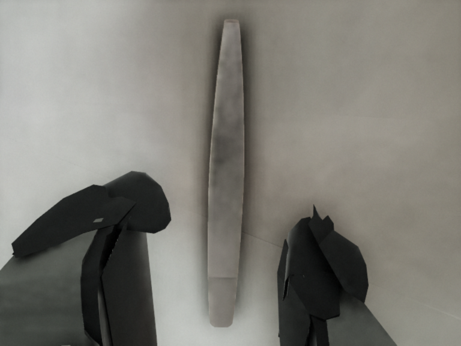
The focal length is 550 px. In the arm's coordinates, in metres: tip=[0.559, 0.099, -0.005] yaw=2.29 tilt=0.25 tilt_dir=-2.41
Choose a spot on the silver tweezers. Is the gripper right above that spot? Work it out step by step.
Silver tweezers: pixel (228, 107)
Going straight down, the gripper lands at: (221, 217)
Error right in the image ≈ 0.002 m
Error up in the image ≈ 0.031 m
Image right, in the arm's axes = (cos(yaw), sin(yaw)) = (cos(2.29), sin(2.29)) = (-0.659, 0.752)
Image up, in the arm's axes = (-sin(yaw), cos(yaw)) = (-0.752, -0.659)
Move = error right · image right + error up · image up = 0.002 · (-0.659, 0.752) + 0.031 · (-0.752, -0.659) = (-0.025, -0.019) m
Target = tip + move = (0.559, 0.099) + (-0.025, -0.019) = (0.534, 0.080) m
Distance to move = √((-0.025)² + (-0.019)²) = 0.031 m
Lined up (within 0.02 m)? 0.031 ≥ 0.02, so no
